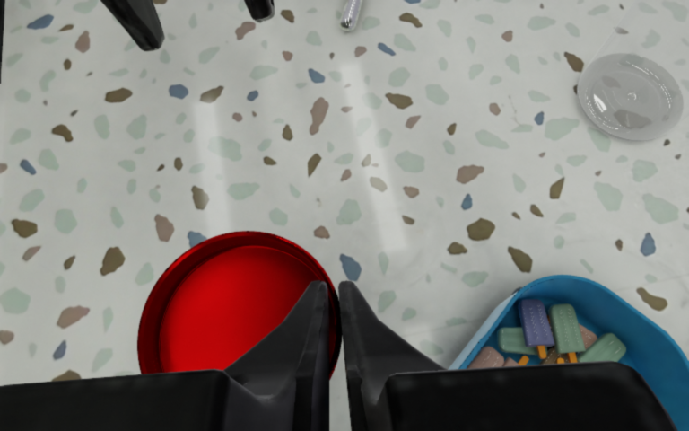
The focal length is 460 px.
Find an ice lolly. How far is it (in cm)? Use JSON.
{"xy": [527, 310], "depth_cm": 27.0}
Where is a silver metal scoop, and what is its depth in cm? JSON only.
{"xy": [349, 10], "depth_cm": 35.3}
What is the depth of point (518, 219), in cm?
30.1
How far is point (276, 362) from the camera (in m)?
0.084
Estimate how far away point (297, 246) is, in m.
0.154
